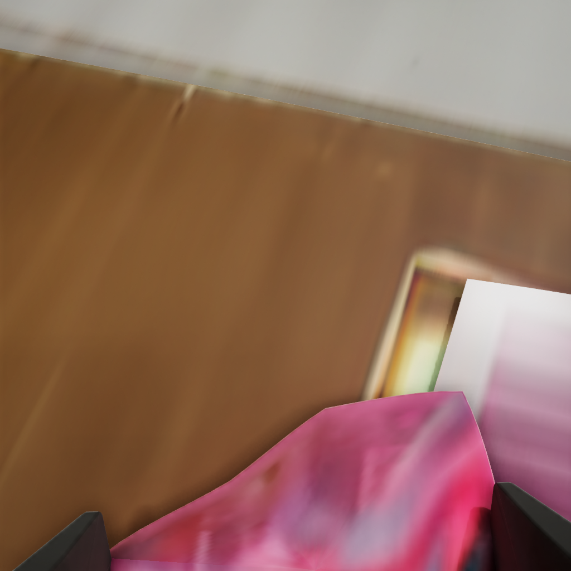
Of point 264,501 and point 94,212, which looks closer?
point 264,501

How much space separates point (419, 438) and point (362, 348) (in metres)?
0.035

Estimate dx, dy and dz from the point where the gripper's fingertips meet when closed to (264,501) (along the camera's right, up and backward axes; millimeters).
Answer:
(-6, 4, 0)

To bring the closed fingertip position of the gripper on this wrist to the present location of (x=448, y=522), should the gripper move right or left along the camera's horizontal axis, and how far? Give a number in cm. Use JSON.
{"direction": "right", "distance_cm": 2.7}

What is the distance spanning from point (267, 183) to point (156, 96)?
5.0 centimetres

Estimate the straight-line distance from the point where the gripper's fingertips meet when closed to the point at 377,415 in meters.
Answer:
0.025

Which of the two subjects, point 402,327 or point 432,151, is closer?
point 402,327

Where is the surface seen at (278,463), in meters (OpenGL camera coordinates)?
(-0.001, -0.033, -0.115)

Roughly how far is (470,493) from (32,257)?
122 mm

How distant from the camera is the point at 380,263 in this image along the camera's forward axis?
0.512 feet

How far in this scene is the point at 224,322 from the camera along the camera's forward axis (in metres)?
0.150

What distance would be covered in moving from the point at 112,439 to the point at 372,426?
0.060 m

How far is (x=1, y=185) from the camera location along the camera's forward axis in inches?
6.91

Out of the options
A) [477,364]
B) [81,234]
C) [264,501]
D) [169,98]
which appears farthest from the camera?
[169,98]

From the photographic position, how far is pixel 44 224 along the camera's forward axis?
6.61 inches

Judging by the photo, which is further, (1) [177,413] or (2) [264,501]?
(1) [177,413]

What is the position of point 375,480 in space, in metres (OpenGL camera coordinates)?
(0.016, -0.035, -0.108)

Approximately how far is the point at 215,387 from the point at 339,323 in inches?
1.31

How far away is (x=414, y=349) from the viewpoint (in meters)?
0.144

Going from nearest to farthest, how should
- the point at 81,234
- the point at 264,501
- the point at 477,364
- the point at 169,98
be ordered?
the point at 264,501
the point at 477,364
the point at 81,234
the point at 169,98

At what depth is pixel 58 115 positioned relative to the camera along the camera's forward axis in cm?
18.8

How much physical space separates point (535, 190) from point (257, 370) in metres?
0.090

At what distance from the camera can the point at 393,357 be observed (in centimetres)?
14.3

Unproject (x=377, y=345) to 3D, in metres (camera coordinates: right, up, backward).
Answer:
(0.022, -0.014, -0.145)

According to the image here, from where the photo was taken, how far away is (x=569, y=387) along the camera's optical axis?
134 millimetres

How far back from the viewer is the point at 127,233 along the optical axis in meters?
0.165
